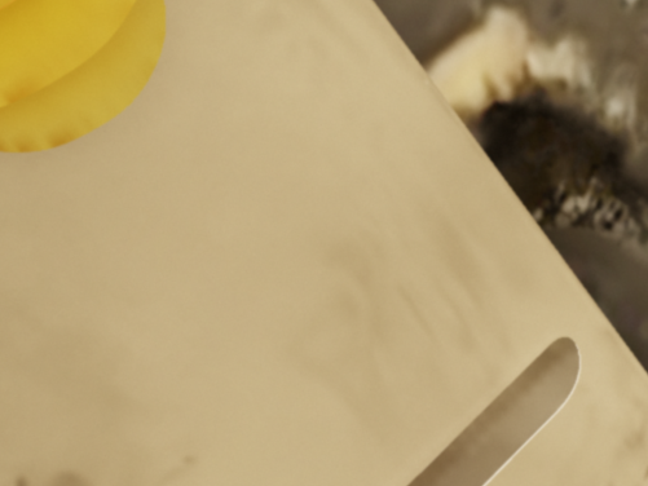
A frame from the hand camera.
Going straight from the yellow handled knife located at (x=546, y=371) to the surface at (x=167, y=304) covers 9.5 centimeters.
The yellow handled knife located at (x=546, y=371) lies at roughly 21.4 centimeters from the camera.
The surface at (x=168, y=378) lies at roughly 18.7 centimeters from the camera.
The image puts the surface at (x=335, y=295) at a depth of 19.4 centimeters.
